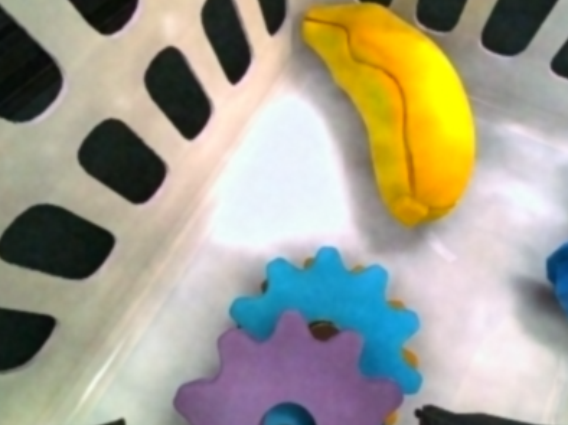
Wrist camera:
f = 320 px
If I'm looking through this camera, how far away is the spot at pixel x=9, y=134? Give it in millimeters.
69 mm

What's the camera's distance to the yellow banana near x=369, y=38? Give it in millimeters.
105 mm

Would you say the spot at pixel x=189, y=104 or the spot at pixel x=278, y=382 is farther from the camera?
the spot at pixel x=189, y=104

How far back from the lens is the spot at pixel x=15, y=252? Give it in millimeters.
131 mm

